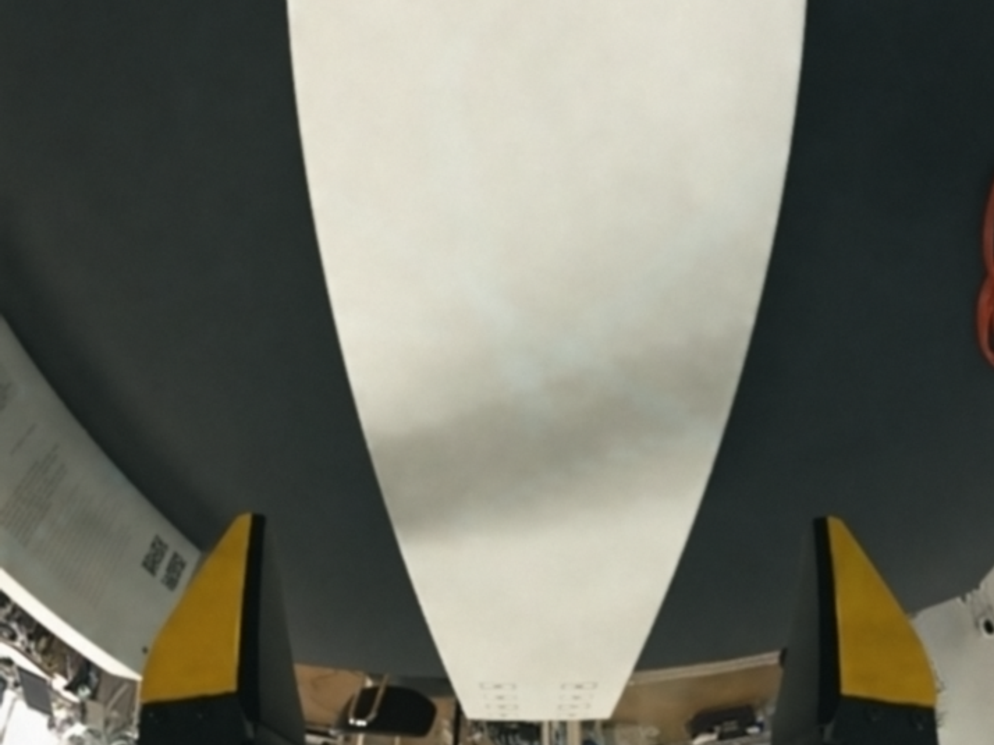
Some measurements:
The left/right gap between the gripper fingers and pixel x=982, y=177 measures nineteen centimetres right.
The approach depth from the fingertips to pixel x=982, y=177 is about ten centimetres.
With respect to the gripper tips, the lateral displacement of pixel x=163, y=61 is fourteen centimetres left.
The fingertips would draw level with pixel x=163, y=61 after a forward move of eleven centimetres.
